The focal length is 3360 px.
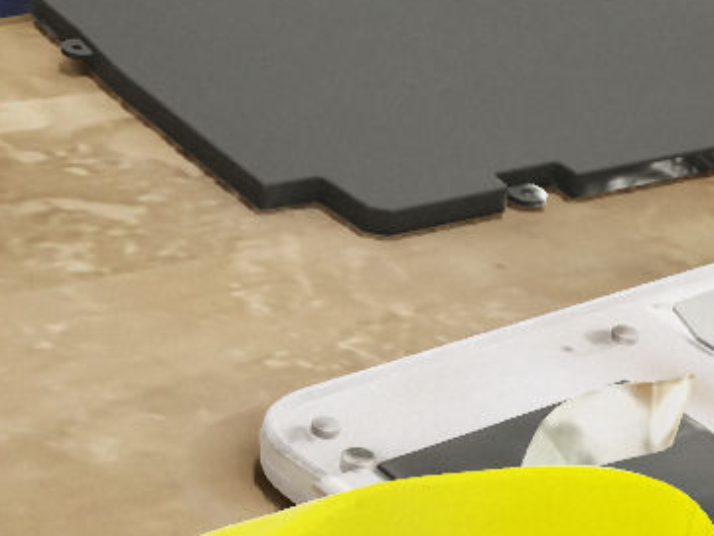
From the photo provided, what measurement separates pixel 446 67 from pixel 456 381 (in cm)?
13.6

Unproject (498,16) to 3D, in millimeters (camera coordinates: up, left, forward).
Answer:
(56, -31, 743)

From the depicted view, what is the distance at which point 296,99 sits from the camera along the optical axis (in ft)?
2.27

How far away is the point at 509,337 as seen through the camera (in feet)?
2.00

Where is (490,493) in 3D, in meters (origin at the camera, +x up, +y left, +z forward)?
(-0.028, -0.017, 0.418)

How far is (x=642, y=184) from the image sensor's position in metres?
0.69

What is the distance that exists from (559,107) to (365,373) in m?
0.13

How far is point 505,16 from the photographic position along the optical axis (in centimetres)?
74.3

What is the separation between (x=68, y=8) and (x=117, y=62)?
0.087 ft

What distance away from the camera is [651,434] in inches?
20.69

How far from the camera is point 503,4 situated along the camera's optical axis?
74.9cm

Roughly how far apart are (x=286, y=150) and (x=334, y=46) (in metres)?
0.05

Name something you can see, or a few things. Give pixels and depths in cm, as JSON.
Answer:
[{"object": "black laptop battery", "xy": [462, 107], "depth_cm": 69.8}]

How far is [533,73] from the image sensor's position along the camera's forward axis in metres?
0.72

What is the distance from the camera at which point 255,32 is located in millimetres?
717
